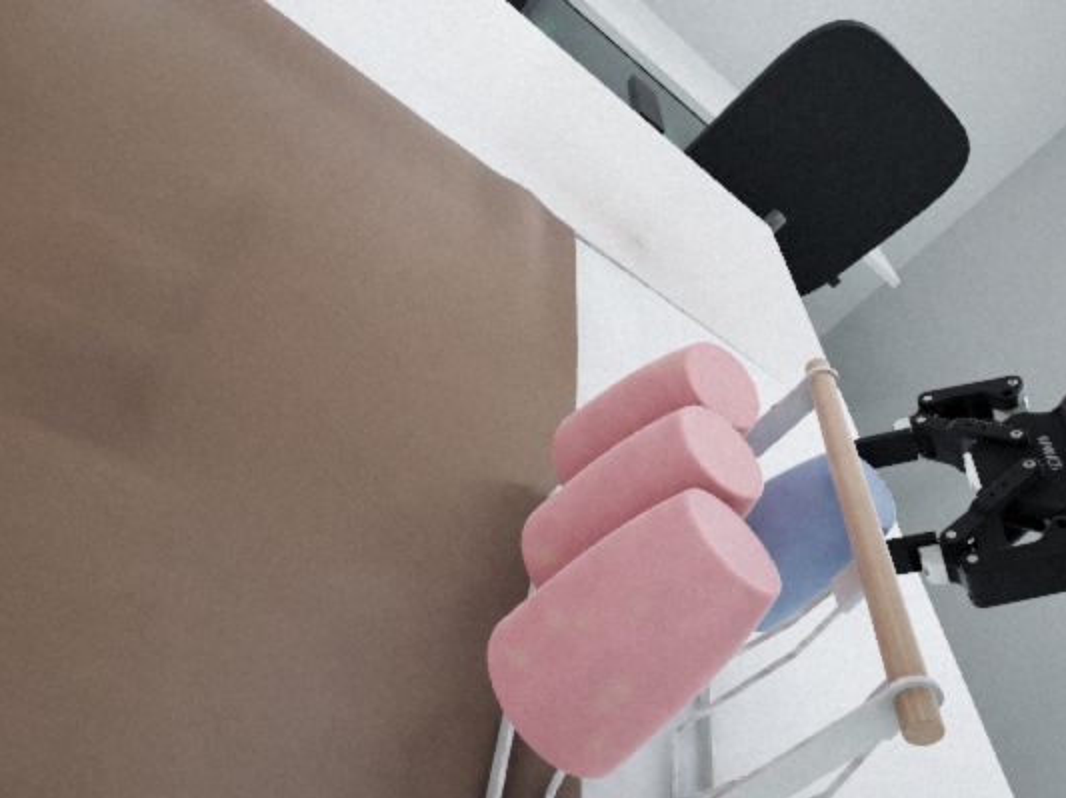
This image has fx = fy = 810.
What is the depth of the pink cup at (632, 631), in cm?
31.5
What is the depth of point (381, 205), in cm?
62.4
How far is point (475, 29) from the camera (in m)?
1.083
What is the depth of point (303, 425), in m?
0.425
